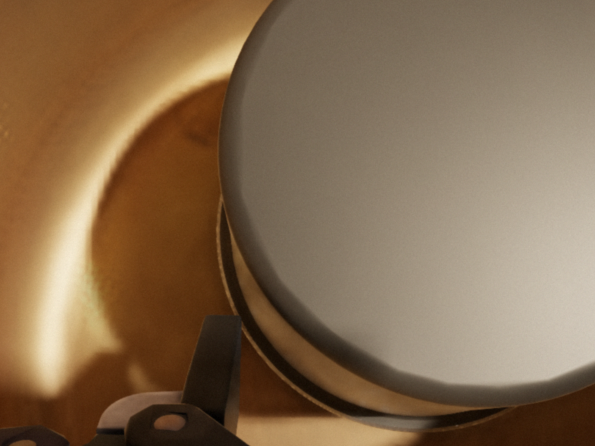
Pixel (164,318) appears at a camera distance of 22 centimetres.
The estimated depth of pixel (386,199) from the camera is 14 centimetres.
Depth comparison of pixel (65,249) and pixel (418,288): the farther is pixel (65,249).
Comparing pixel (69,30) and pixel (189,241), the smaller distance from the camera belongs to pixel (69,30).
Pixel (69,30) and pixel (418,288) sit about 10 centimetres from each other.
The distance from the camera to pixel (214,253) is 22 centimetres.
The straight-line distance between pixel (386,199) and pixel (189,241) is 9 centimetres.
